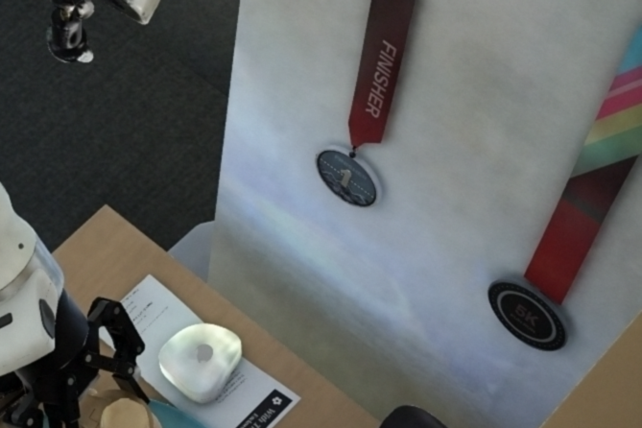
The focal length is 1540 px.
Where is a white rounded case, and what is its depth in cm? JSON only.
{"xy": [197, 356], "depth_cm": 160.0}
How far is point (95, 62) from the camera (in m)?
2.740
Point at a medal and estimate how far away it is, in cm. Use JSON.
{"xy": [601, 165], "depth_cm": 120.7}
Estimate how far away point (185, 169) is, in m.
2.639
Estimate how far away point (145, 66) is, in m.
2.738
